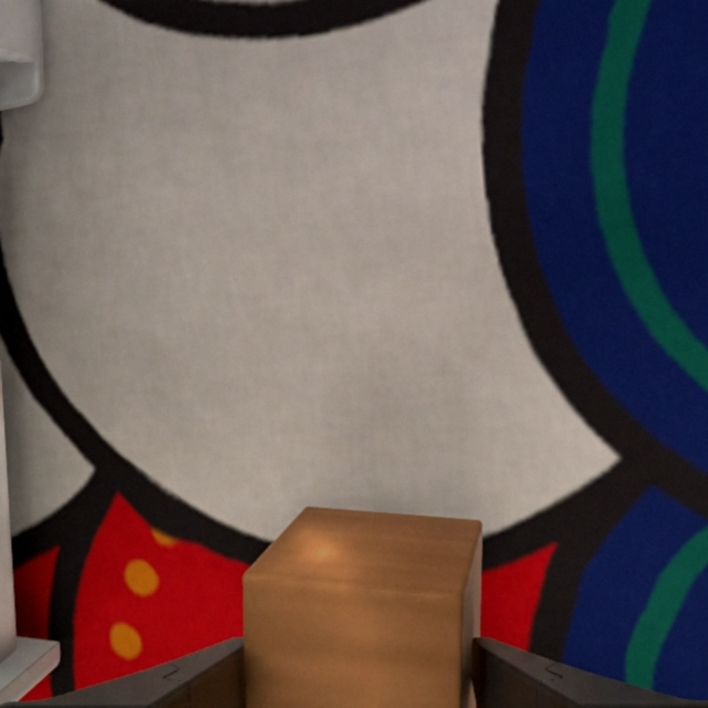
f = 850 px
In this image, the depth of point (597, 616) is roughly 25.1 cm.
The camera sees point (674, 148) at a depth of 22.6 cm.
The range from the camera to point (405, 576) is 19.0 cm.
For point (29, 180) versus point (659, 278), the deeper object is point (29, 180).
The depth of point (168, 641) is 28.4 cm.
